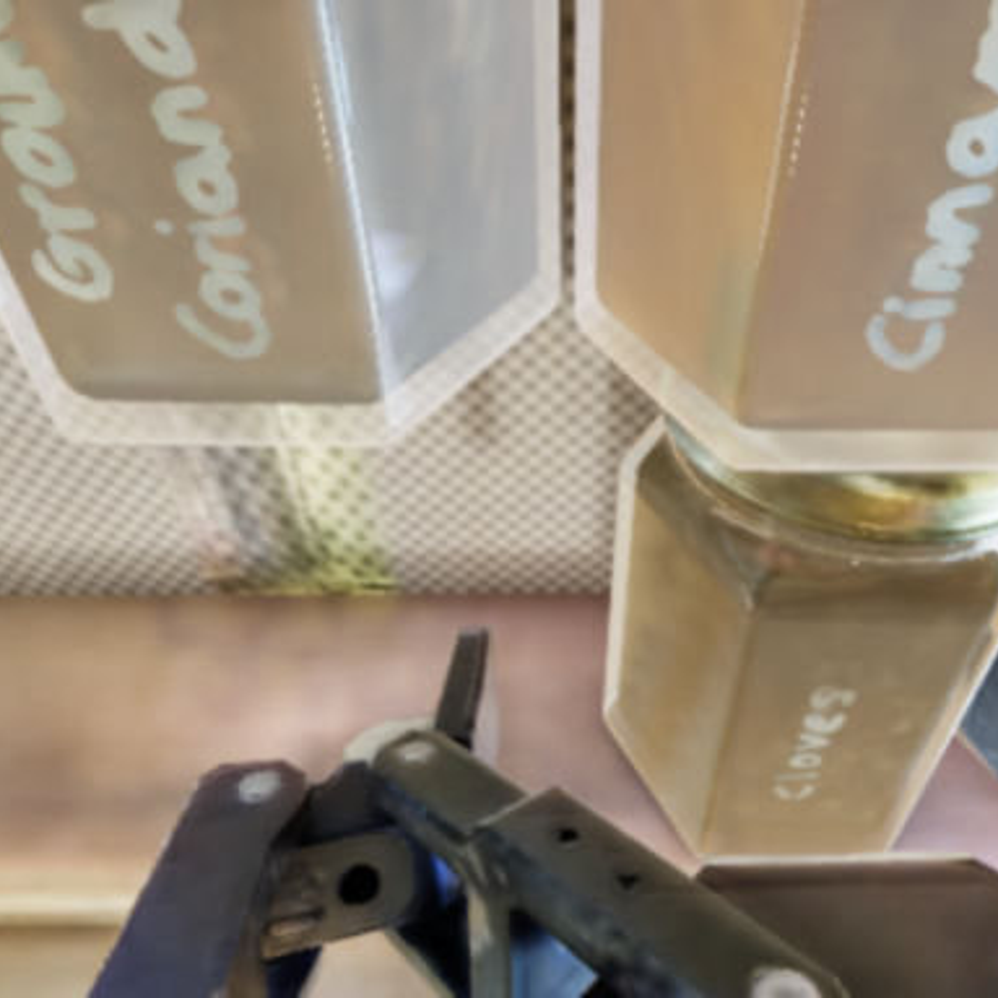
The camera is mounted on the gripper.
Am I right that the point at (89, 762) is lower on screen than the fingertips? Yes.
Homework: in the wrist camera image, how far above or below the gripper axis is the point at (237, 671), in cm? Looks like 2.3 cm down.
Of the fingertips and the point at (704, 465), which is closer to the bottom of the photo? The fingertips are nearer the bottom of the photo than the point at (704, 465).
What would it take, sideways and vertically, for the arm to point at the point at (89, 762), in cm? That's 13.7 cm to the left and 3.4 cm down.
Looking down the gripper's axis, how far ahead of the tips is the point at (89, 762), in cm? Roughly 1.6 cm.
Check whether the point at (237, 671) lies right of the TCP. no
